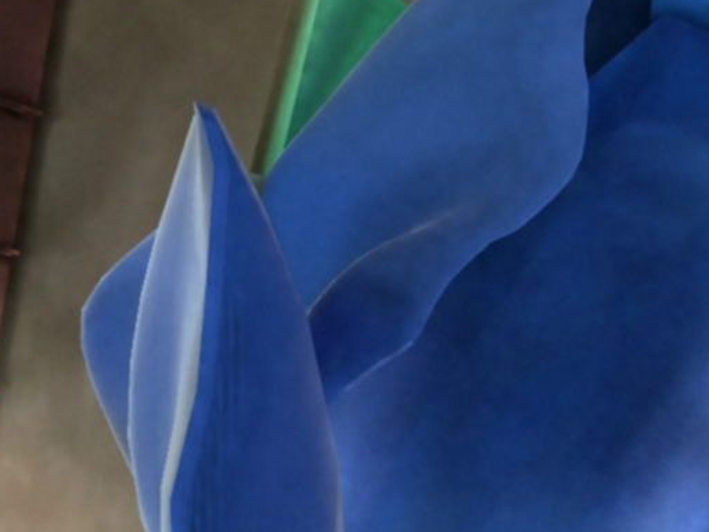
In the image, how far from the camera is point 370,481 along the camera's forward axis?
469 millimetres

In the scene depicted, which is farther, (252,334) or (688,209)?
(688,209)

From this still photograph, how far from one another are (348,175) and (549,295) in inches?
3.77

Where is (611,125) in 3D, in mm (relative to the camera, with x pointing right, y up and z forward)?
(107, 58, 466)

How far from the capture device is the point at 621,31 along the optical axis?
1.808 feet

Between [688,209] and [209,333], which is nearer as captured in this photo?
[209,333]

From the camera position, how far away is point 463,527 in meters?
0.43

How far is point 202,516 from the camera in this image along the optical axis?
0.10 meters

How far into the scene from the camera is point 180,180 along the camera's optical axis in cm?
15.2

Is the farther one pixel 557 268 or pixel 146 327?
pixel 557 268

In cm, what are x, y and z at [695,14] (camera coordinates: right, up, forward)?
(14.5, 10.6, 47.5)

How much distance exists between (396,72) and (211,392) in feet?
1.18

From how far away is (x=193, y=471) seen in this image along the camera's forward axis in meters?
0.10

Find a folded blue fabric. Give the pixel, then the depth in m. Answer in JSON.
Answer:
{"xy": [230, 496], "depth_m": 0.106}

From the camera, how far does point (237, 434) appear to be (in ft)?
0.34

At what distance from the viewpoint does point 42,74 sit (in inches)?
40.17

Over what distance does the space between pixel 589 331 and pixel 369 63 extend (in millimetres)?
145

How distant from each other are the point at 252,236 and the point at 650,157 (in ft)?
1.21
